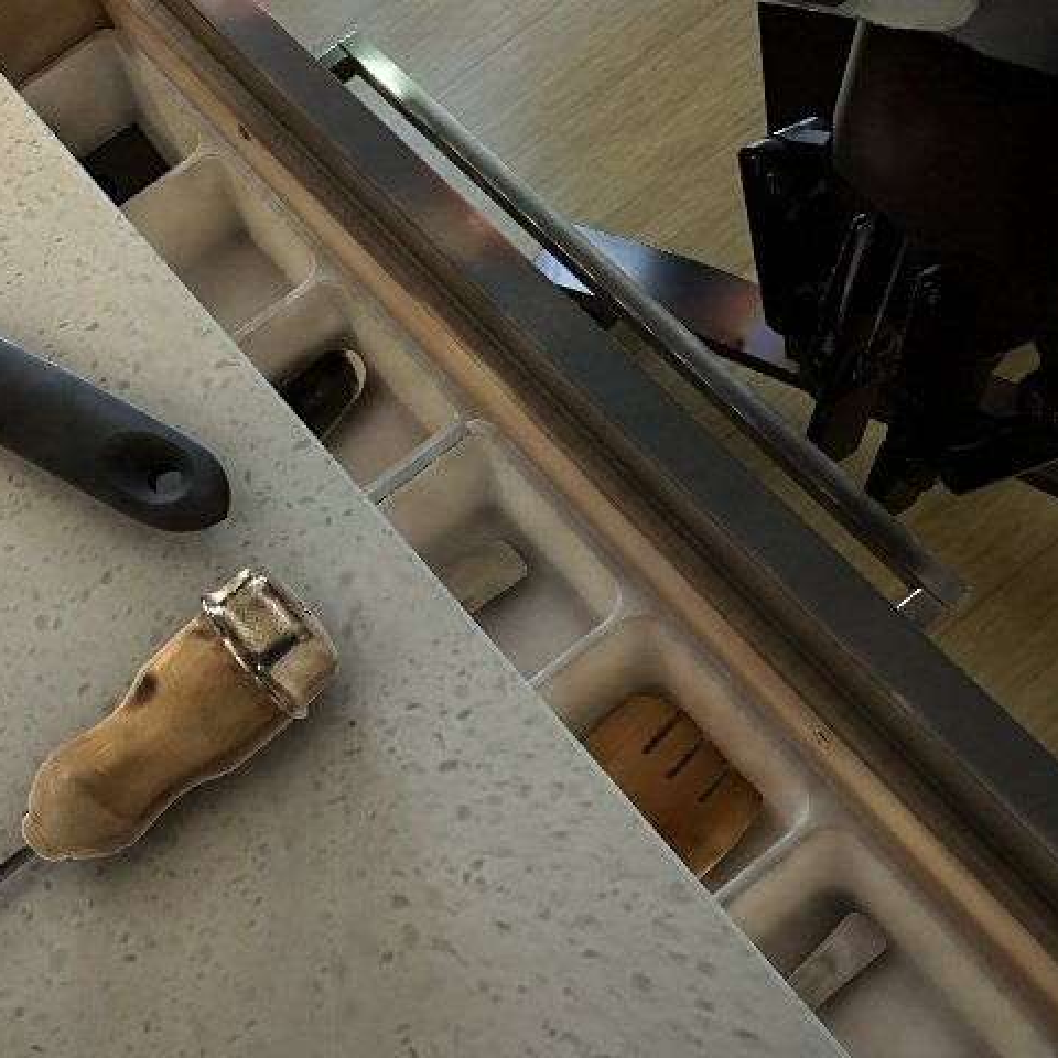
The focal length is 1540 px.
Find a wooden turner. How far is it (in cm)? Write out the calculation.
Position in the image: (684, 818)
Edge pixels: (616, 712), (734, 841)
Apparent span = √((734 - 616)² + (841 - 712)²) = 175 px
Actual span ≈ 5.8 cm
Distance from the camera = focal length · actual span / apparent span = 1540 · 5.8 / 175 = 51.0 cm
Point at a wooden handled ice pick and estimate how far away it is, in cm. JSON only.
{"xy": [142, 763], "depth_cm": 36.1}
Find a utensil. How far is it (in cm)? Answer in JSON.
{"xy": [851, 946], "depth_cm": 47.4}
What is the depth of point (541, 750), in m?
0.369
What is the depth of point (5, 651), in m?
0.416
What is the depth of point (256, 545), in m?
0.414
